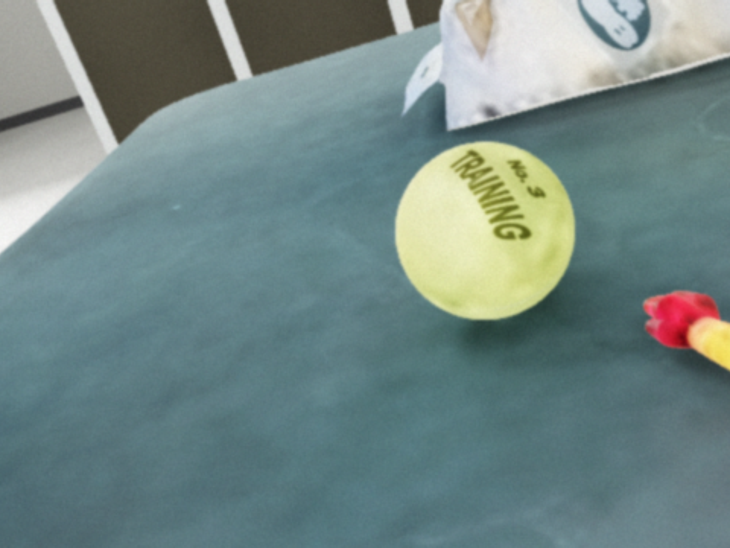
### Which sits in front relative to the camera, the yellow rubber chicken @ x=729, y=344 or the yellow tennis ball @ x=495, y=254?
yellow rubber chicken

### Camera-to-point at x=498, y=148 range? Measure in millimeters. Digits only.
309

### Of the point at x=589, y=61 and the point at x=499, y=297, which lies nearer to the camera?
point at x=499, y=297

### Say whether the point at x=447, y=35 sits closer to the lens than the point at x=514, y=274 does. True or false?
False.

